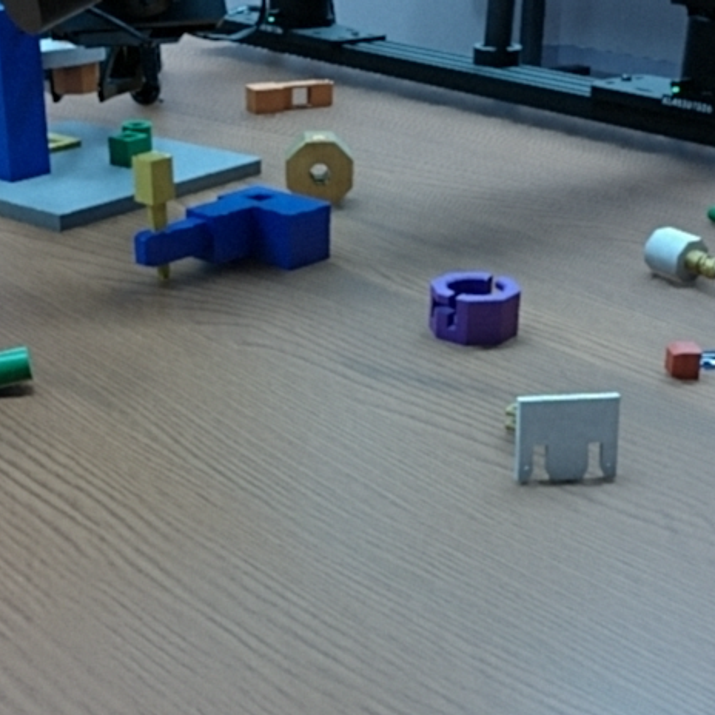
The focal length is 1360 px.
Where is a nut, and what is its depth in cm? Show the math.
Position in the image: (484, 324)
Edge pixels: (430, 309), (519, 309)
Apparent size = 519 - 430 = 89 px
Physical size ≈ 4.4 cm
Distance = focal length * physical size / apparent size = 1360 * 4.4 / 89 = 67.2 cm
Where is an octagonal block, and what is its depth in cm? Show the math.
Position in the image: (307, 187)
Edge pixels: (285, 168), (354, 168)
Apparent size = 354 - 285 = 69 px
Physical size ≈ 4.5 cm
Distance = focal length * physical size / apparent size = 1360 * 4.5 / 69 = 88.7 cm
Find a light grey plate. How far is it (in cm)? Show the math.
Position in the image: (560, 433)
Edge pixels: (516, 439), (617, 434)
Apparent size = sqrt((617 - 516)^2 + (439 - 434)^2) = 101 px
Physical size ≈ 4.0 cm
Distance = focal length * physical size / apparent size = 1360 * 4.0 / 101 = 53.9 cm
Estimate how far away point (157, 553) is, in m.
0.48
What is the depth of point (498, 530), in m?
0.50
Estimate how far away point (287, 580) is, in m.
0.46
